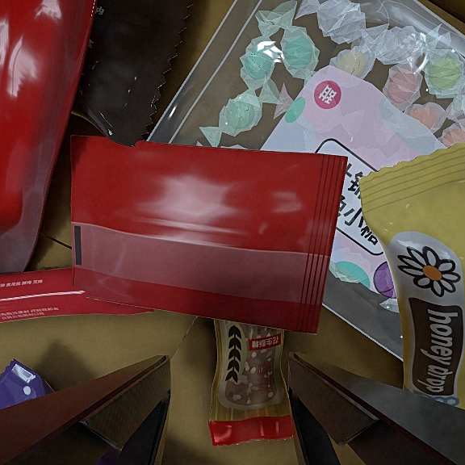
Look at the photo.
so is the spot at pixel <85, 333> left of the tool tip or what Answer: Yes.
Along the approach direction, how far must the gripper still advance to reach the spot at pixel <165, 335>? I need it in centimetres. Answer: 1.7 cm.
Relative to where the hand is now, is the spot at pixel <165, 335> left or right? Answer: Left.
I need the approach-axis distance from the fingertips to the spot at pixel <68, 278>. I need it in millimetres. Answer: 9 mm.
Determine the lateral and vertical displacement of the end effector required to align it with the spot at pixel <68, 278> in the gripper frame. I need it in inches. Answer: Left by 2.2 in, up by 1.2 in.
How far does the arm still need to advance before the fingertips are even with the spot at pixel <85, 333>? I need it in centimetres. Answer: 1.7 cm.
